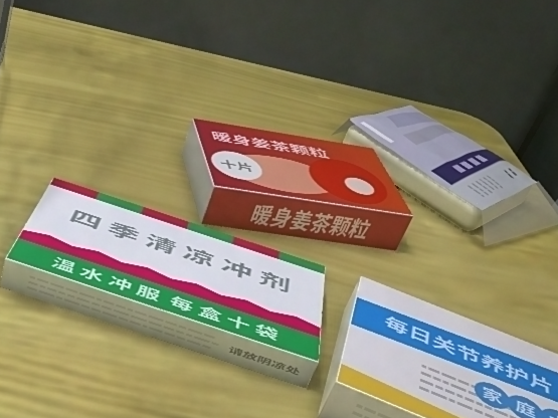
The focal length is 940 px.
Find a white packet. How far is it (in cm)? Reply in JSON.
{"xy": [448, 180], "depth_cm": 52.6}
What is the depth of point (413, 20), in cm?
64.6
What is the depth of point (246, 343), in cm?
37.5
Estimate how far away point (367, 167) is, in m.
0.505
